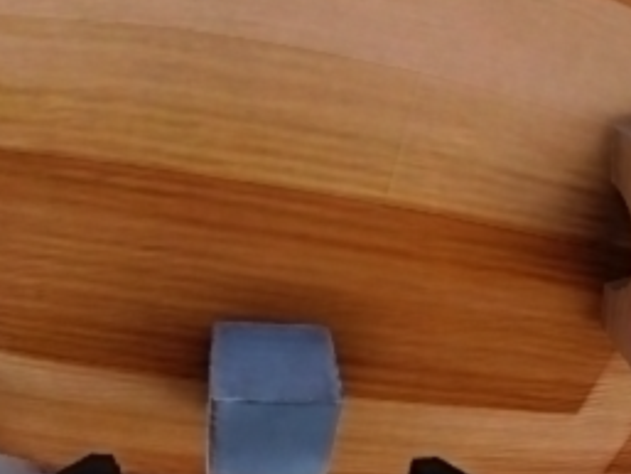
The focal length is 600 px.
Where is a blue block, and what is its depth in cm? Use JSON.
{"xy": [303, 399], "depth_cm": 12.8}
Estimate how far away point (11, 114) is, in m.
0.12
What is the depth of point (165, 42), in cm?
11.6
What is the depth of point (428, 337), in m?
0.15
